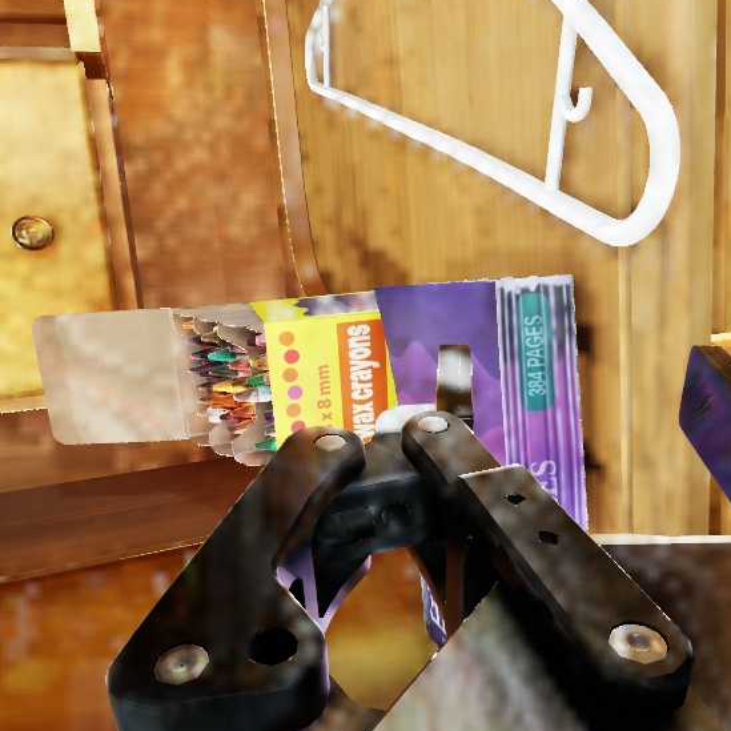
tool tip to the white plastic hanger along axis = 0.032 meters.
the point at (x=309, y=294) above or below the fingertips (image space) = Above.
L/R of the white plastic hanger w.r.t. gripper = Right.
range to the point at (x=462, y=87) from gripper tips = 0.167 meters.
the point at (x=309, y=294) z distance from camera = 0.561 meters.
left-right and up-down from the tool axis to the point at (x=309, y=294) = 0.128 meters to the left, then 0.110 meters down.
